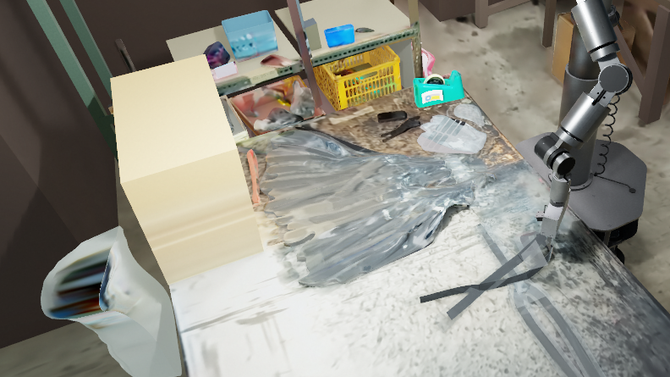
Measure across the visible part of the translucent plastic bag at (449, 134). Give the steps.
Physical span ≈ 22.9 cm
Edges: (425, 132), (486, 139)
Span in the image = √((486 - 425)² + (139 - 132)²) = 61 px
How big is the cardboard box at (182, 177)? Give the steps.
Physical span ≈ 67.1 cm
Edges: (146, 68), (213, 269)
Span in the image = √((213 - 146)² + (269 - 68)²) = 212 px
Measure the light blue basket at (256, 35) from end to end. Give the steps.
Physical span ≈ 17.0 cm
Edges: (228, 42), (274, 28)
Span in the image = √((274 - 228)² + (42 - 28)²) = 48 px
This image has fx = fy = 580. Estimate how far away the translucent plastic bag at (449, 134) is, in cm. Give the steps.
Distance from the camera = focal length · physical span / span in the image = 580 · 22.9 / 61 = 217.7 cm
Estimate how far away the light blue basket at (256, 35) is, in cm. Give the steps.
Distance from the camera = focal length · physical span / span in the image = 580 · 17.0 / 48 = 205.4 cm
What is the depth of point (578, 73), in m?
2.139
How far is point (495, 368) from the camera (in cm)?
150.6
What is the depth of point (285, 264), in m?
1.793
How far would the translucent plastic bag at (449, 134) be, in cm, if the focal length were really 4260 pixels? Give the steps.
Distance from the camera = focal length · physical span / span in the image = 4260 · 22.9 / 61 = 1599.2 cm
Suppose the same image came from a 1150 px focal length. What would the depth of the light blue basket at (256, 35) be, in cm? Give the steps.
Distance from the camera = focal length · physical span / span in the image = 1150 · 17.0 / 48 = 407.3 cm
